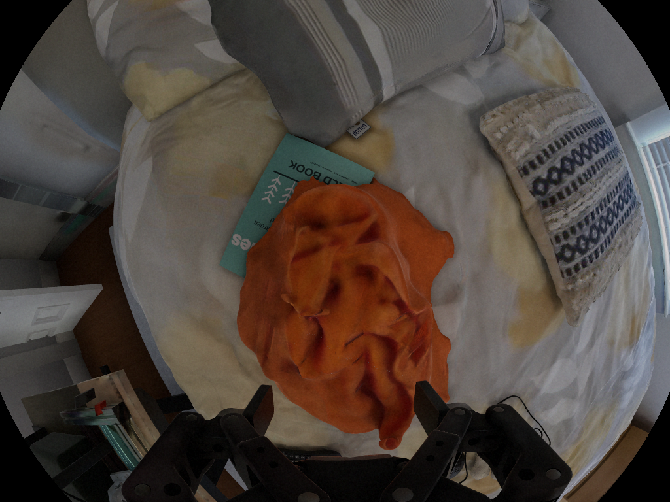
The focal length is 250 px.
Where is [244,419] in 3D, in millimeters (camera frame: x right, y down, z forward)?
(-39, 73, 86)

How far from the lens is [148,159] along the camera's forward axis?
38.5 cm

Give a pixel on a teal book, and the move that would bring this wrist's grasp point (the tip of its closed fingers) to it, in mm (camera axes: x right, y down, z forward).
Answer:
(311, 160), offset (-44, -232, 235)

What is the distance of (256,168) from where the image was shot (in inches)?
15.39

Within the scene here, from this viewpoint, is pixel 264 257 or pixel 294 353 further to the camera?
pixel 264 257

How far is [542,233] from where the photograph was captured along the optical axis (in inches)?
14.59

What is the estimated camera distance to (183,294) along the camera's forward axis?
1.229 feet

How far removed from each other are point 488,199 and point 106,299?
5.930 ft

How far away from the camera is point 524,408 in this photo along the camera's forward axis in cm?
38.2

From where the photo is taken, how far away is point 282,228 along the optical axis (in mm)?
329

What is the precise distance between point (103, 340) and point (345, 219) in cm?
173.0

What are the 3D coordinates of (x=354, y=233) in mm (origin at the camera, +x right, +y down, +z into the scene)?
(21, -20, 274)

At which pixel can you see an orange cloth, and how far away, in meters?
(342, 241), 0.266 meters

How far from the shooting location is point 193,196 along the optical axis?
38.7cm

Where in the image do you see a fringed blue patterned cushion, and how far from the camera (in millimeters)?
(568, 211), 317 millimeters

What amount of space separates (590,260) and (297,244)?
21.27 inches

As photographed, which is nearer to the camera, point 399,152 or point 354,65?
point 354,65

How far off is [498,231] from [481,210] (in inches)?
2.33

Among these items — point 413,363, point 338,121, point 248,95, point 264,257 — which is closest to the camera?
point 413,363

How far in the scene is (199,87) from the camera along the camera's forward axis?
0.389m
